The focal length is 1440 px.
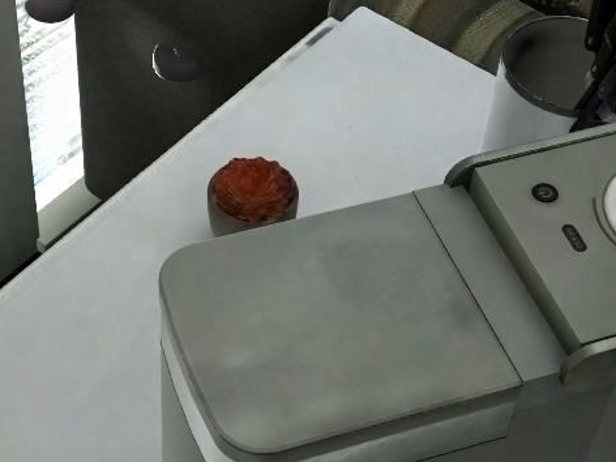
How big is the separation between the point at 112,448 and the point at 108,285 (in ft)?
0.423

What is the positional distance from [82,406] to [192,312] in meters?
0.338

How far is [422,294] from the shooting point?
1.960ft

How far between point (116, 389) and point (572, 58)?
0.364 meters

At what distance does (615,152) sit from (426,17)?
0.608 m

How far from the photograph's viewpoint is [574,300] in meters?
0.587

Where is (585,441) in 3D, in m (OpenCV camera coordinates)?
(0.120, 0.091, 0.631)

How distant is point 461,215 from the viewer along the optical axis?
628 mm

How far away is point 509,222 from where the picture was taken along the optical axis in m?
0.613

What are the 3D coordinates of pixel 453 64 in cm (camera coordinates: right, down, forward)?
(11.4, -13.0, 113.1)

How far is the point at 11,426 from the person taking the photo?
884 millimetres

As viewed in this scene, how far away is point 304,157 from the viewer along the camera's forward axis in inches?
41.47

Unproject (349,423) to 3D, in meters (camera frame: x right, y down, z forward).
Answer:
(0.016, 0.074, 0.552)

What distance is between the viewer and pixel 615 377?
1.934 feet

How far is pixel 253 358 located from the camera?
56.9 cm

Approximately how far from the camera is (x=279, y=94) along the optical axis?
109.5 centimetres
